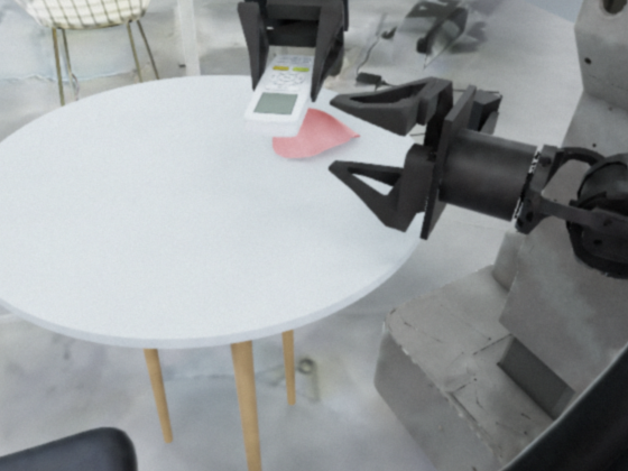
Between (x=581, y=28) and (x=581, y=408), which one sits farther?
(x=581, y=28)

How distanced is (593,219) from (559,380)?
0.536m

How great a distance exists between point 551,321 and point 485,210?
43.3 centimetres

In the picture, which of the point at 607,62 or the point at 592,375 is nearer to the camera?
the point at 607,62

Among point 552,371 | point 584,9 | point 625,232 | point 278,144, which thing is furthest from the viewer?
point 552,371

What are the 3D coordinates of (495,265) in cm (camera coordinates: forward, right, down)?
(102.2, 37.1, 6.0)

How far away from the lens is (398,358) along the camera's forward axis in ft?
2.973

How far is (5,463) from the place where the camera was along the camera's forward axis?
0.807 ft

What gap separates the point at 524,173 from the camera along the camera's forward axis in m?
0.335

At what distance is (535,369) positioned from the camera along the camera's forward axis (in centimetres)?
79.0

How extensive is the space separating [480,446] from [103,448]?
0.663 m

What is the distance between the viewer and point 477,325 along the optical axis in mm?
930

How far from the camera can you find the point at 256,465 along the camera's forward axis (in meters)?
0.713

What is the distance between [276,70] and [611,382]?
1.259 feet

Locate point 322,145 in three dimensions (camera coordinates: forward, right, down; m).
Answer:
(0.572, 0.010, -0.105)

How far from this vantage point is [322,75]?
0.477 metres

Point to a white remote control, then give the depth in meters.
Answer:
(284, 97), 0.438 meters

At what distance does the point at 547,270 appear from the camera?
68.8cm
